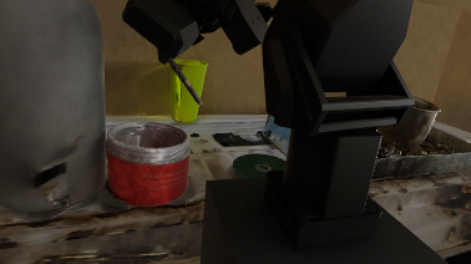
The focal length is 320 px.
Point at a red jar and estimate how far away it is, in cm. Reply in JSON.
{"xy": [151, 181], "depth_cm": 37.5}
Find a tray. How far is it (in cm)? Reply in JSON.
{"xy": [462, 160], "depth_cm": 61.4}
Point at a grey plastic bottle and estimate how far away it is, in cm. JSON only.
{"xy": [54, 41], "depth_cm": 31.0}
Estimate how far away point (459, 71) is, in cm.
107.2
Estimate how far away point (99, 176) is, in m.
0.396
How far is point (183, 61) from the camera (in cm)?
69.9
